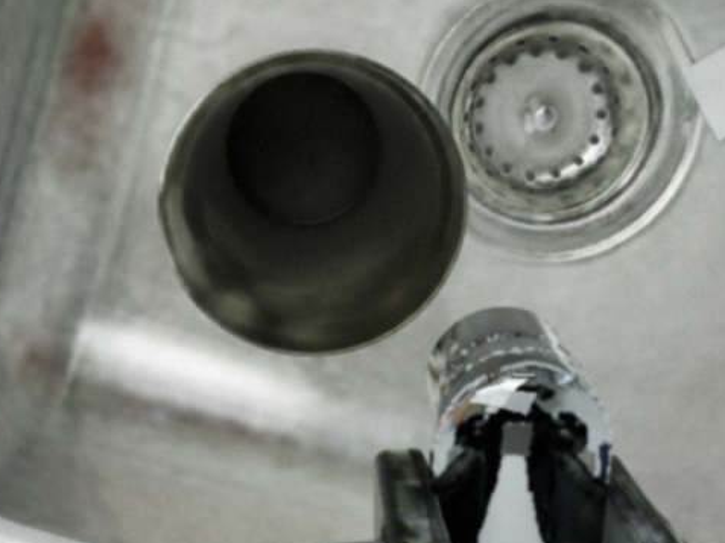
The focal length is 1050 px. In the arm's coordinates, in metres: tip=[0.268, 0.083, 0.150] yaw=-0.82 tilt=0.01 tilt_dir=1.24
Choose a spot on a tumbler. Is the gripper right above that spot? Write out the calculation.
Tumbler: at (303, 157)
Where the gripper would land: (401, 268)
Offset right in the image ~ -0.033 m
Offset up in the image ~ 0.022 m
Image right, in the arm's axes = (cos(yaw), sin(yaw)) = (cos(-0.82), sin(-0.82)) = (0.682, -0.731)
Image up, in the arm's axes = (-sin(yaw), cos(yaw)) = (0.731, 0.682)
Move = offset right * image right + offset up * image up = -0.033 * (0.682, -0.731) + 0.022 * (0.731, 0.682) = (-0.006, 0.039) m
New position = tip + move = (0.268, 0.083) + (-0.006, 0.039) = (0.262, 0.122) m
Distance to move = sqrt((-0.006)**2 + 0.039**2) = 0.039 m
Lined up (within 0.02 m)? 0.039 >= 0.02, so no
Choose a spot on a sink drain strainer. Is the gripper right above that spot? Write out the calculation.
Sink drain strainer: at (561, 85)
Where the gripper would land: (401, 268)
Offset right in the image ~ 0.078 m
Offset up in the image ~ 0.050 m
Image right, in the arm's axes = (cos(yaw), sin(yaw)) = (cos(-0.82), sin(-0.82)) = (0.682, -0.731)
Image up, in the arm's axes = (-sin(yaw), cos(yaw)) = (0.731, 0.682)
Move = offset right * image right + offset up * image up = 0.078 * (0.682, -0.731) + 0.050 * (0.731, 0.682) = (0.090, -0.023) m
New position = tip + move = (0.268, 0.083) + (0.090, -0.023) = (0.358, 0.060) m
Distance to move = sqrt(0.090**2 + (-0.023)**2) = 0.093 m
Lined up (within 0.02 m)? 0.093 >= 0.02, so no
